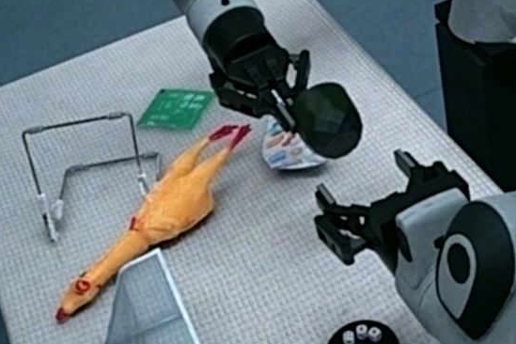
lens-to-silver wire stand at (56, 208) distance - 4.3 feet
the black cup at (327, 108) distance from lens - 3.6 feet
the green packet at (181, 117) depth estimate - 4.9 feet
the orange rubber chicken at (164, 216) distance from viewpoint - 4.1 feet
